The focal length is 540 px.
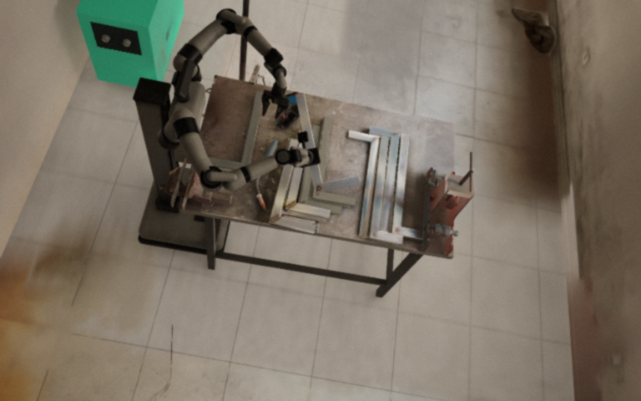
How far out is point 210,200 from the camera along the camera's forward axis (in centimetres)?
231.4

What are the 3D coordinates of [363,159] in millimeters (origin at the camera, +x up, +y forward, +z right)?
(197, 2581, 205)

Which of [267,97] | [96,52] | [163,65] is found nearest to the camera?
[267,97]

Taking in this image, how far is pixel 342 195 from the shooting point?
8.051 feet

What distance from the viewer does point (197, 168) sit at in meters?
2.04

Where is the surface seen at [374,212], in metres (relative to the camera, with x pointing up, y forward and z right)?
(-0.054, 2.432, 0.242)

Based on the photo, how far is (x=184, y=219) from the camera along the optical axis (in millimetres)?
3067

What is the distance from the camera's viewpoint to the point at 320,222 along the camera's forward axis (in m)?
2.40

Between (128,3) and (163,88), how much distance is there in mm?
1176

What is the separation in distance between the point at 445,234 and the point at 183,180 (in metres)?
1.59

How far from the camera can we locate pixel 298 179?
2.44 metres

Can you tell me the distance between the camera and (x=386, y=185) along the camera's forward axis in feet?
8.21

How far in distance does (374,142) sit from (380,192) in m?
0.28

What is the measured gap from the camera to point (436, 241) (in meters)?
2.46

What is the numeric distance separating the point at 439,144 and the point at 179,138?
1291mm

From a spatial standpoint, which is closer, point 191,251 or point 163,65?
point 191,251

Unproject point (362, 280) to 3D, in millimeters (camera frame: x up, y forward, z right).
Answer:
(-448, 3043, 237)

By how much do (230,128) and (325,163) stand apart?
0.47 meters

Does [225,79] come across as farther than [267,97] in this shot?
Yes

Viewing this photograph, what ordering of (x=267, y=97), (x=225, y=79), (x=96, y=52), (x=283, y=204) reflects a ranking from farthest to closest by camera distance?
(x=96, y=52) > (x=225, y=79) > (x=283, y=204) > (x=267, y=97)

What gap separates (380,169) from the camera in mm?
2536

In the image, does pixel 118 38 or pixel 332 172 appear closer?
pixel 332 172

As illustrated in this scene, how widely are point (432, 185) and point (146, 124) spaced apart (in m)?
1.33
